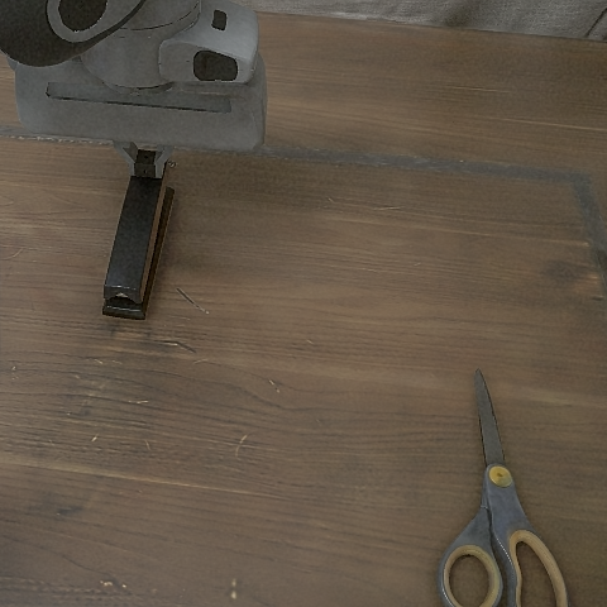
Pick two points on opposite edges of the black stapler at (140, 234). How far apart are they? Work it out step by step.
Physical span ≈ 12.9 cm
Endpoints: (120, 318), (154, 177)
Span in pixels = sqrt((154 - 120)^2 + (318 - 177)^2) = 145 px
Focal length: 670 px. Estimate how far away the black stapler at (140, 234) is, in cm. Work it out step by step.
Distance from the camera = focal length * physical span / span in pixels = 670 * 12.9 / 145 = 59.6 cm
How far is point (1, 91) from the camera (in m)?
0.751
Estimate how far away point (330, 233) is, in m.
0.638
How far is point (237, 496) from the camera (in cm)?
48.7
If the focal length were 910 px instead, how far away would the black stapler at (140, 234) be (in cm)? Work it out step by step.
Distance from the camera = focal length * physical span / span in pixels = 910 * 12.9 / 145 = 81.0 cm
